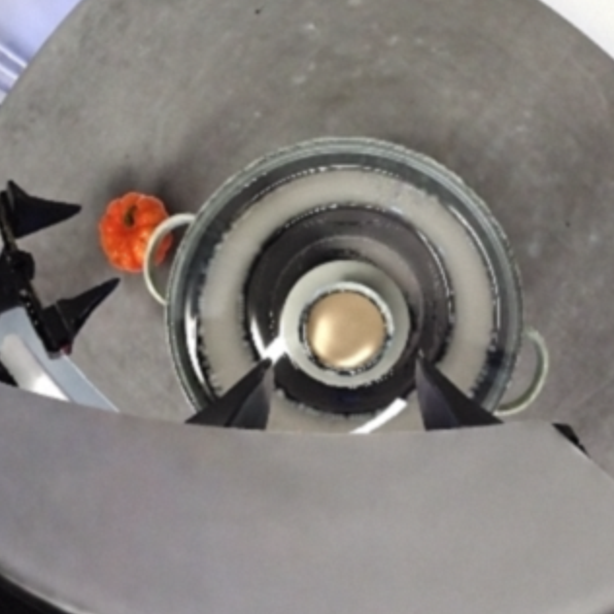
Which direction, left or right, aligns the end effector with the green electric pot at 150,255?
left
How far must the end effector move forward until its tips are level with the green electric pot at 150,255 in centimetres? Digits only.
9.5
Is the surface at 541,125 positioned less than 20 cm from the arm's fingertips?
no
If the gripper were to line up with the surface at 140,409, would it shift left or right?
left
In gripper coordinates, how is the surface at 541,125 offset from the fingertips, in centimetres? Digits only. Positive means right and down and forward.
[22.9, -11.0, 27.5]
